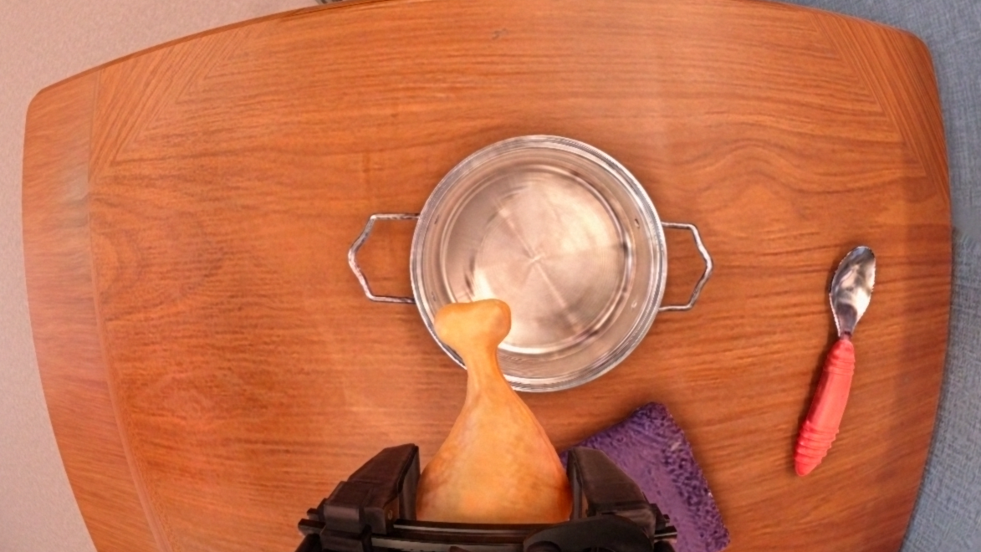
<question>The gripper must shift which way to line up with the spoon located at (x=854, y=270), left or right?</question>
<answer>Right, I think.</answer>
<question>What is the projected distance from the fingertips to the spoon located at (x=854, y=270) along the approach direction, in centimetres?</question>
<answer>Approx. 6.0 cm.</answer>
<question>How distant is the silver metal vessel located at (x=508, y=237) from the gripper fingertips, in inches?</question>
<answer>Approximately 3.9 in.</answer>
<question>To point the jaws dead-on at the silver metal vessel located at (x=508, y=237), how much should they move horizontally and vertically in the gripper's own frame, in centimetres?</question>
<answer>Shift 0.5 cm right and 8.1 cm up.</answer>
